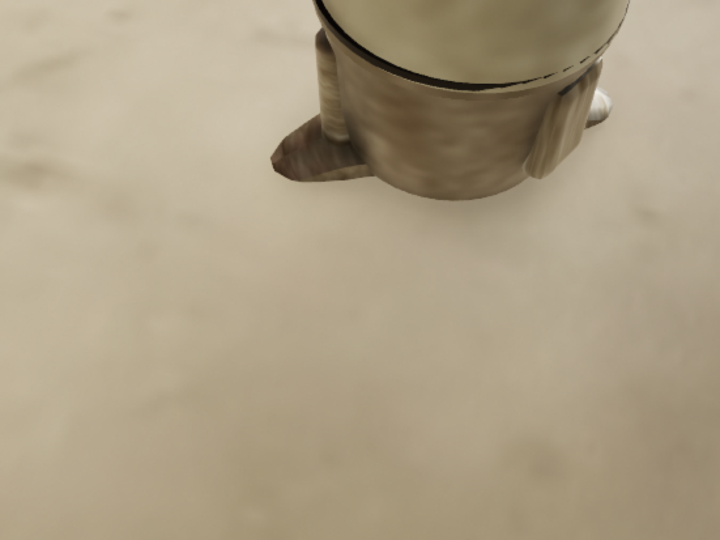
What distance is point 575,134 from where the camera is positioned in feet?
0.726

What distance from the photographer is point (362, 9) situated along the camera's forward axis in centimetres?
19.0

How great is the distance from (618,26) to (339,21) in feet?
0.166

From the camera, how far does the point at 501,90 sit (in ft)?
0.637

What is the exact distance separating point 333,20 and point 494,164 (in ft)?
0.141

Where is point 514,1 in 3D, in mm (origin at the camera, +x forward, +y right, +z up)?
(178, 25, 43)

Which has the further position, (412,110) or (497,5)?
(412,110)

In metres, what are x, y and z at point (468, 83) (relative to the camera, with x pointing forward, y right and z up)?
(0.192, 0.019, 0.032)

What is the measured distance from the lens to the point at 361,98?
21.2 cm

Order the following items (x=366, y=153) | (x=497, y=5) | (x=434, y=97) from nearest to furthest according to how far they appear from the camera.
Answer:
(x=497, y=5) < (x=434, y=97) < (x=366, y=153)

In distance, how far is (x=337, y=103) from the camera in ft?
0.731

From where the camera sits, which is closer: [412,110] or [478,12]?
[478,12]

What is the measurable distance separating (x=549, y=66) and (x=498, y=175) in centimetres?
3.5

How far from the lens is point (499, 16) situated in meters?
0.180

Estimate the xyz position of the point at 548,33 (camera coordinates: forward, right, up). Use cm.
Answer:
(18.6, 3.1, 3.9)

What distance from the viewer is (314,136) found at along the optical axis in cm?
23.7

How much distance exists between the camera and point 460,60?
188 millimetres

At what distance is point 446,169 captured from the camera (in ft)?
0.714

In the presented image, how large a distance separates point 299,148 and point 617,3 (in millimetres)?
75

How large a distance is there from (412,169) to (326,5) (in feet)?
0.124

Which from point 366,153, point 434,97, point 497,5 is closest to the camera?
point 497,5

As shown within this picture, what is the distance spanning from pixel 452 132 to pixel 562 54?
2.6cm
